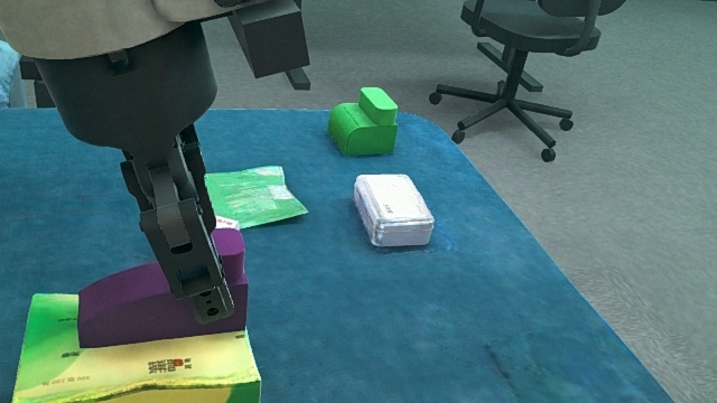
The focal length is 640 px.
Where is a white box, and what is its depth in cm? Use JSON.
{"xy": [406, 219], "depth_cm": 61.1}
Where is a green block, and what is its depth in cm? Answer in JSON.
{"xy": [376, 129], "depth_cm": 75.4}
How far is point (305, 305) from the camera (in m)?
0.534
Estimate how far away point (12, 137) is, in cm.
68.5
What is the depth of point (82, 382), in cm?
34.9
